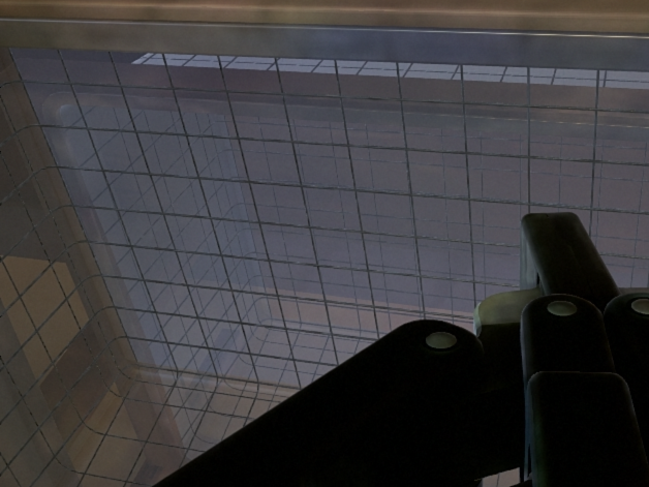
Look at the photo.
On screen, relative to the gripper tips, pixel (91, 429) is lower.
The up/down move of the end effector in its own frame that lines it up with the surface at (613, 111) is 1.8 in down.
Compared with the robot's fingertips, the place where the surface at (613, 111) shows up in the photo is higher.
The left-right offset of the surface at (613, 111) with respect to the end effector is 3.3 in to the right.
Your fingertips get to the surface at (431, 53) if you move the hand 0.8 in to the left, 1.0 in up and 3.1 in forward.
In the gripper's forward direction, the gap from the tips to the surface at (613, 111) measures 10.4 in.
